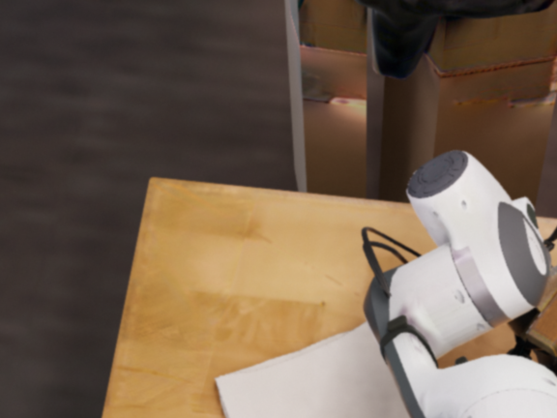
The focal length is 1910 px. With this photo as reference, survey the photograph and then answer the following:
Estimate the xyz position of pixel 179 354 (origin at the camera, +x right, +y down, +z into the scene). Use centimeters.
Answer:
(-11.5, 16.9, 221.4)

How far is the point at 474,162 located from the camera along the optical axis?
1877 millimetres

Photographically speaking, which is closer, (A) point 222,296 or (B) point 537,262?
(B) point 537,262

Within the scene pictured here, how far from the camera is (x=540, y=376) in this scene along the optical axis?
5.358 ft

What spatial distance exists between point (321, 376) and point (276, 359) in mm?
58

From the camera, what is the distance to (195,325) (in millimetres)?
2232

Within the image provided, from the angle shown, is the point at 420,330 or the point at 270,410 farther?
the point at 270,410

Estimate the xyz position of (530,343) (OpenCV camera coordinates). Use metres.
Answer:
(0.267, 0.142, 2.015)

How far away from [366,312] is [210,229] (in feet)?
1.53

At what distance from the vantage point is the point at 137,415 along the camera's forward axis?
2178 millimetres

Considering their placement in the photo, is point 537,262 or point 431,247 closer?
point 537,262

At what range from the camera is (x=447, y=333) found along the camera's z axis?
6.039ft

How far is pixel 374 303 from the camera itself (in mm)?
1853

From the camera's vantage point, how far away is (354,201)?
2307 millimetres

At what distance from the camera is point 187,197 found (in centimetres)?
231.8

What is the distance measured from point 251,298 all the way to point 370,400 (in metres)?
0.20

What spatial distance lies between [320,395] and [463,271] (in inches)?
15.64

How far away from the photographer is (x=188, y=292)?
7.394 feet

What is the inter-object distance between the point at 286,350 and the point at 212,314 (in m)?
0.10

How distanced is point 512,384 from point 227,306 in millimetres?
677

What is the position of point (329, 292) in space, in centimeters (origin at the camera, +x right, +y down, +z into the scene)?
(6.0, 9.9, 224.7)
